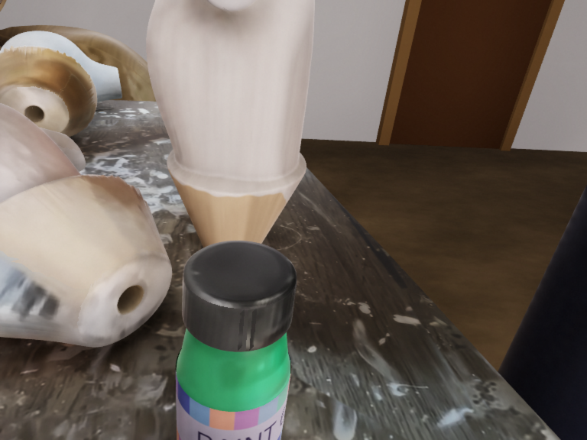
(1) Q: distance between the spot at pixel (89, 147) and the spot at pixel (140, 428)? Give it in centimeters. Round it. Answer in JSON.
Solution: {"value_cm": 31}
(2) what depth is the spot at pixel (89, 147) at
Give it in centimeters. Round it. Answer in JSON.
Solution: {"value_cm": 42}
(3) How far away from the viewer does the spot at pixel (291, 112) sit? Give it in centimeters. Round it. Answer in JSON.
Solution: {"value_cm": 23}
